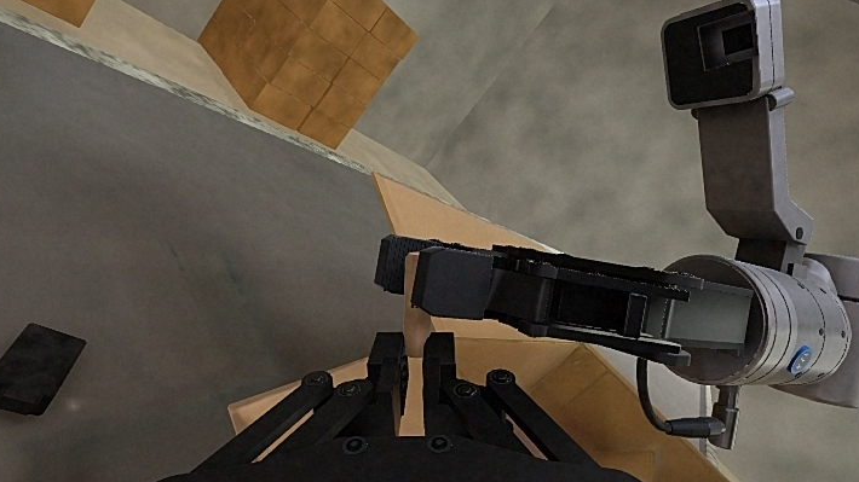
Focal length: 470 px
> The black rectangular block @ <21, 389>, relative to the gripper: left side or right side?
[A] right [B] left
B
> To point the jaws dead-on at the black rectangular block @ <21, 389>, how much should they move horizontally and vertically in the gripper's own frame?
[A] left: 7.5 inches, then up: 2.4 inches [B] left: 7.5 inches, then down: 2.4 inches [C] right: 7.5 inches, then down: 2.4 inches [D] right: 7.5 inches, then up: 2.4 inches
B
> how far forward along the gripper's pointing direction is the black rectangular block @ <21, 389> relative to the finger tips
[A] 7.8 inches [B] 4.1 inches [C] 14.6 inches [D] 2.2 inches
D
